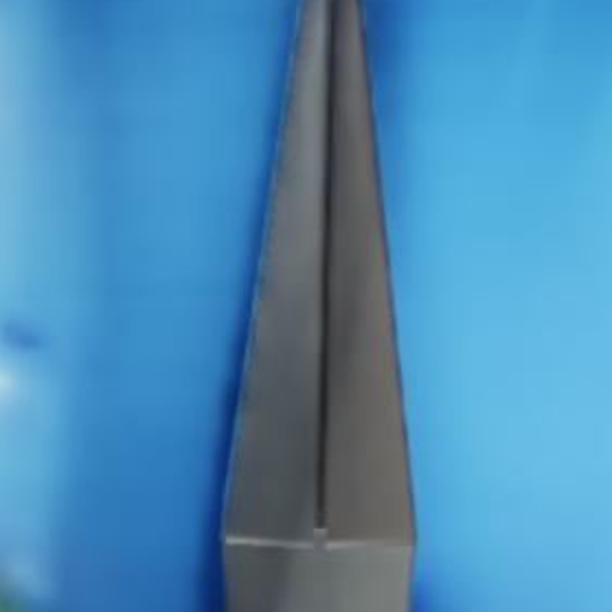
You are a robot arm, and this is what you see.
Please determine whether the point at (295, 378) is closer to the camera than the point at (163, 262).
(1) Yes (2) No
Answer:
(1) Yes
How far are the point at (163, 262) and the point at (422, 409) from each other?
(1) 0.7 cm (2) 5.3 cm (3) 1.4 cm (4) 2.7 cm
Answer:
(4) 2.7 cm
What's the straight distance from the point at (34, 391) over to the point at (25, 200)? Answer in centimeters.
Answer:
1.8 cm.
